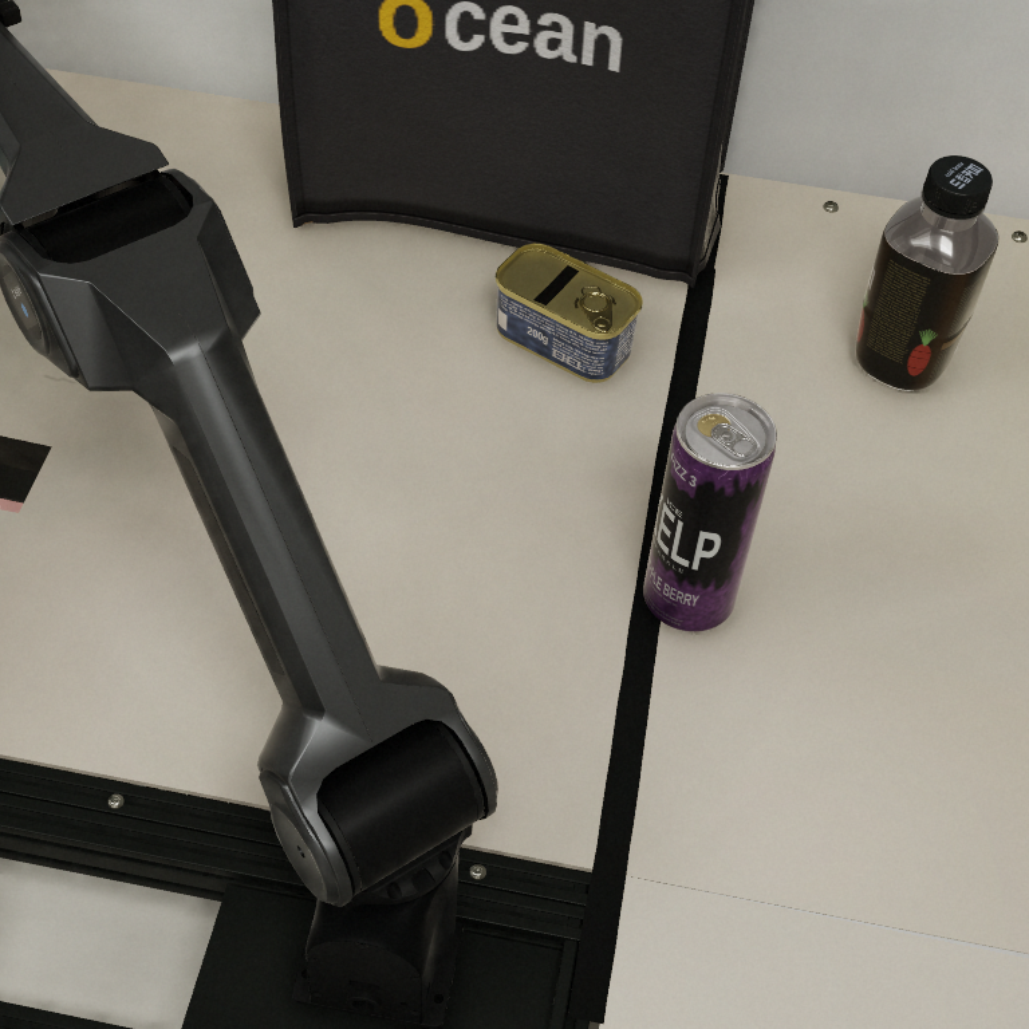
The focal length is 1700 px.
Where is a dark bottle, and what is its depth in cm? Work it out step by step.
Location: (905, 324)
Edges: (871, 273), (975, 308)
Span in the image = √((975 - 871)² + (308 - 273)²) = 110 px
Physical span ≈ 7.2 cm
Depth = focal length · physical span / span in the image = 1700 · 7.2 / 110 = 111.3 cm
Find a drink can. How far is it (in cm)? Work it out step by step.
Location: (704, 525)
Edges: (659, 500), (756, 524)
Span in the image = √((756 - 659)² + (524 - 500)²) = 100 px
Physical span ≈ 5.6 cm
Depth = focal length · physical span / span in the image = 1700 · 5.6 / 100 = 95.2 cm
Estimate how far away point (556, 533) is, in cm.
106.3
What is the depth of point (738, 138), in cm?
126.8
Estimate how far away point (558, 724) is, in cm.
97.4
